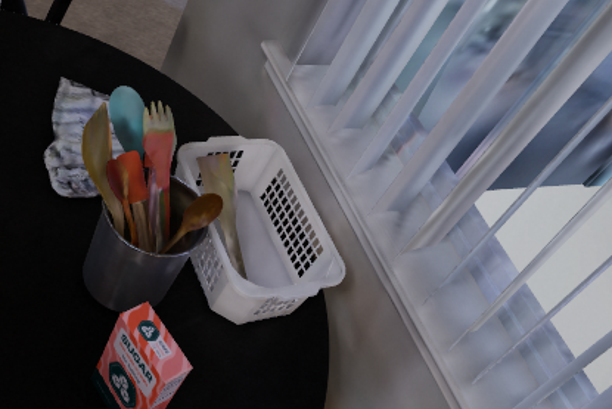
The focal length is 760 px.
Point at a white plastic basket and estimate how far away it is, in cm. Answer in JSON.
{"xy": [238, 306], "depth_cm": 110.1}
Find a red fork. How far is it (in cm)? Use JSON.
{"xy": [155, 143], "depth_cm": 100.7}
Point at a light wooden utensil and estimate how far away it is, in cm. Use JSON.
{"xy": [93, 163], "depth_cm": 93.5}
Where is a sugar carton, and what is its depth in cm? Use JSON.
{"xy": [151, 372], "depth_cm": 85.7}
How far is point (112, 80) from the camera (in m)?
1.370
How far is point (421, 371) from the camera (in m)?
1.144
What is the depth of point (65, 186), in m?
1.144
